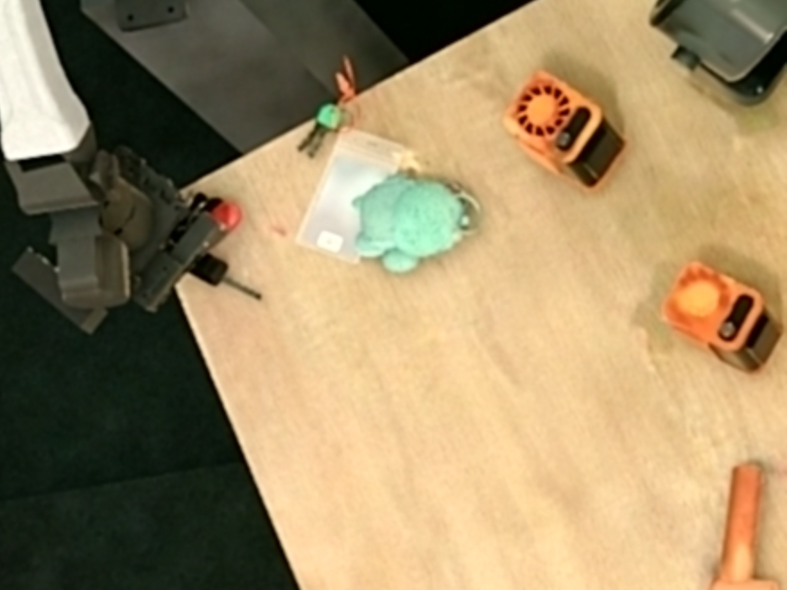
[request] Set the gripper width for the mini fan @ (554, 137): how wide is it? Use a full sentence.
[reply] The real width of the mini fan @ (554, 137) is roughly 0.11 metres.
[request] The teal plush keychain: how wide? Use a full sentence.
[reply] Width-wise, the teal plush keychain comes in at 0.11 metres.
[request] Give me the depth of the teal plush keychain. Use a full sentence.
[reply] In camera coordinates, the teal plush keychain has a depth of 3.19 metres.
